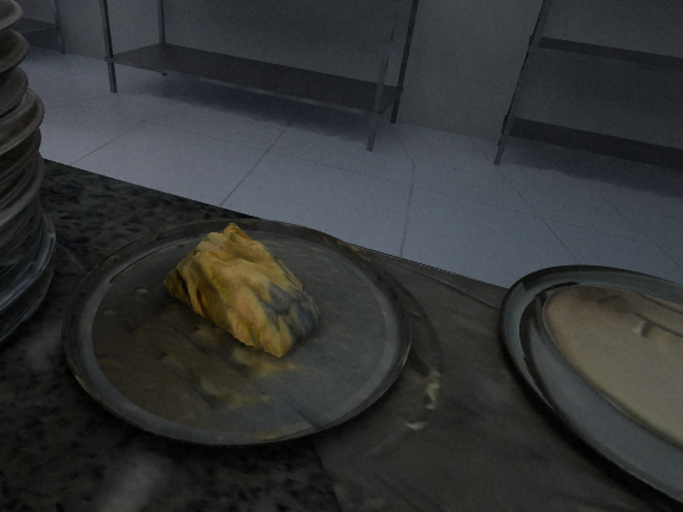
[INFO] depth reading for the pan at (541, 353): 53cm
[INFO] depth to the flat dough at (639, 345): 55cm
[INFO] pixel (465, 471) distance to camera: 40cm
